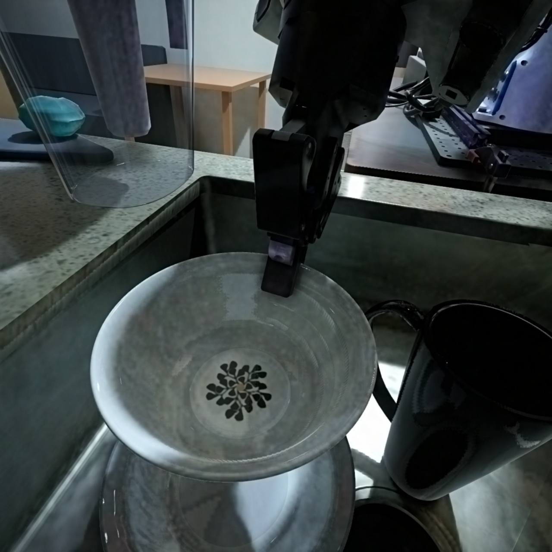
Question: Under 4 in from the camera, the bowl at (208, 351)? (yes/no)
Answer: no

Question: how far is the point at (371, 135) from the black mug at (465, 418) in real life
Answer: roughly 21.8 in

Question: Please tell me the depth of the black mug at (465, 418) as seen from the camera.
Answer: roughly 6.7 in

Question: What's the distance to the point at (106, 316) from the camera position?
Answer: roughly 10.8 in

Question: How distant is the bowl at (208, 351) from the point at (422, 300)?
Answer: roughly 11.9 in

Question: Give me the range from the camera to the point at (521, 192).
Answer: roughly 17.1 in

Question: closest to cam between the point at (372, 186) and the point at (258, 196)?
Answer: the point at (258, 196)

Question: depth from camera for the point at (371, 135)
Answer: roughly 23.5 in

